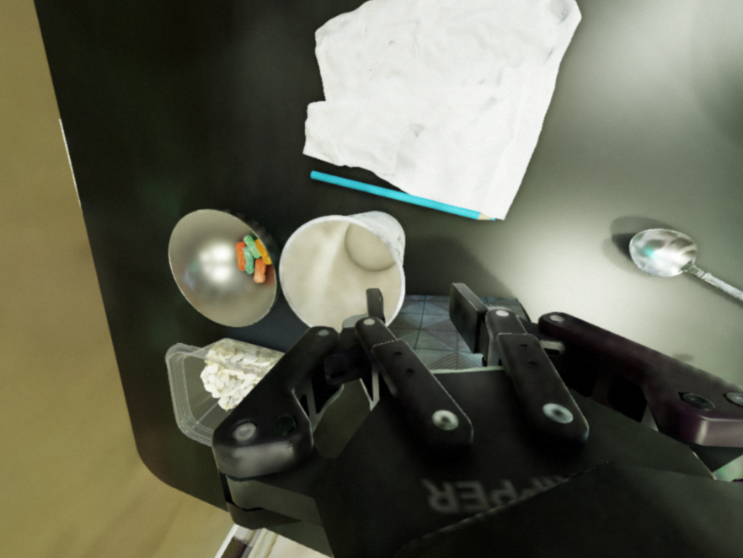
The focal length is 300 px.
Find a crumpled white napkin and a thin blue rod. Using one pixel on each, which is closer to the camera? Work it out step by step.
Crumpled white napkin: at (458, 85), depth ≈ 23.6 cm
Thin blue rod: at (419, 201), depth ≈ 27.1 cm
Compare the depths: 23.6 < 27.1
Answer: crumpled white napkin
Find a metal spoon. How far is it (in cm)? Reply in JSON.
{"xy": [653, 244], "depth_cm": 23.5}
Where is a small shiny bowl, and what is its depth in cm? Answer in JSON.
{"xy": [195, 241], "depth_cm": 32.6}
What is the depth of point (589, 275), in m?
0.260
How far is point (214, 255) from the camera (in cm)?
34.5
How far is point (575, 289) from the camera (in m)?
0.267
